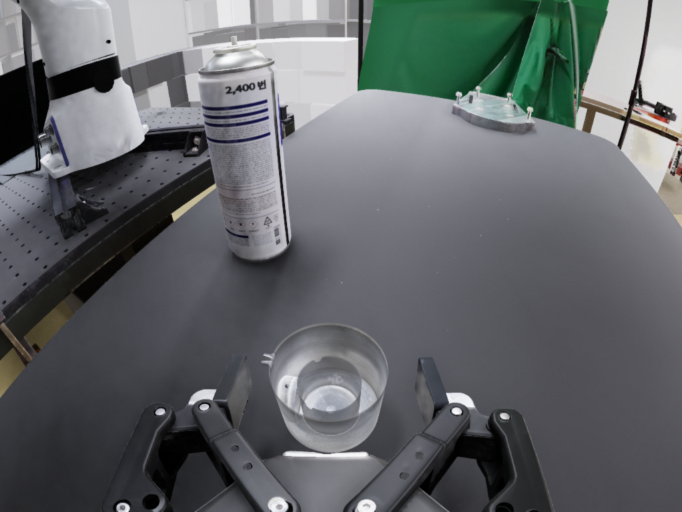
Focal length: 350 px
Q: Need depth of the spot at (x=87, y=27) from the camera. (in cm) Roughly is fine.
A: Looks like 29 centimetres.
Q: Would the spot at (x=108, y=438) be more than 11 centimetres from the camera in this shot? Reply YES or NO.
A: YES
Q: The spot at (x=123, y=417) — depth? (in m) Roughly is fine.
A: I'd say 0.18 metres.
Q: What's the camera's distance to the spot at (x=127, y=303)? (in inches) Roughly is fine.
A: It's roughly 10 inches from the lens.
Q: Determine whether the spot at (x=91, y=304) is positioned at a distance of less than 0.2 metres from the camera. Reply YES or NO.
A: NO
